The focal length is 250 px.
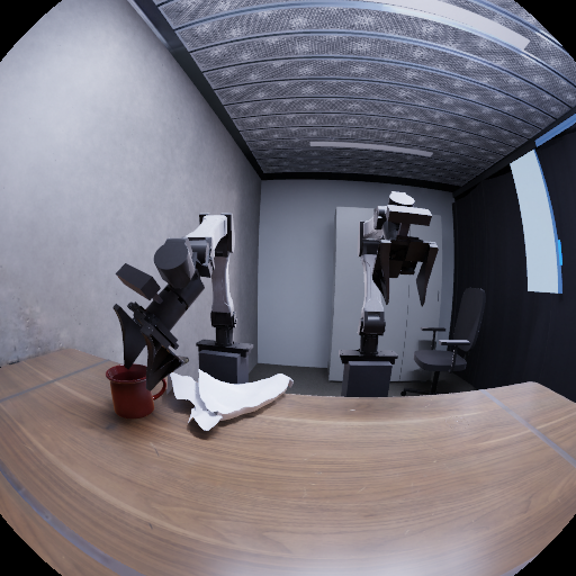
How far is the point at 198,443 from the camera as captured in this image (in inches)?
12.72

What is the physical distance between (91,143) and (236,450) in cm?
107.7

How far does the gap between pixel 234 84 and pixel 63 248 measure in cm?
145.0

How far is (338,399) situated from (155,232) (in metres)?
1.136

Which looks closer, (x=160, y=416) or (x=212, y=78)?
(x=160, y=416)

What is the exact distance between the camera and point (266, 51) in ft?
3.194

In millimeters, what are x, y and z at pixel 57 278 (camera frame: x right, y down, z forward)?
(-757, -31, 586)

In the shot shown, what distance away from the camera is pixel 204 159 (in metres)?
1.560

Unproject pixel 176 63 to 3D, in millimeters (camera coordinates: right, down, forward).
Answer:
(-664, -1332, 968)

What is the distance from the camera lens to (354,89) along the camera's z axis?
1279 mm

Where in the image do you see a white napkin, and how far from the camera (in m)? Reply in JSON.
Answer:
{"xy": [232, 405], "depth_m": 0.430}

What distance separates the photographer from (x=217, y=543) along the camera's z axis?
0.149 m

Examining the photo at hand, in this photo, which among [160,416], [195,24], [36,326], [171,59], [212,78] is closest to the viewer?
[160,416]

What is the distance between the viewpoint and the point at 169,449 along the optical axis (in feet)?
0.966

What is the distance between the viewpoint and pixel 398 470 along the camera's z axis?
0.263m

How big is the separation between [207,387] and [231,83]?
1761 mm

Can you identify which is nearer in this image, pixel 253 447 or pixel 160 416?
pixel 253 447

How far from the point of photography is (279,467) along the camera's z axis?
28.7 centimetres

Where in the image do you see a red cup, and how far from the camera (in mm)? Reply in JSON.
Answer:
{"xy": [124, 381], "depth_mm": 340}
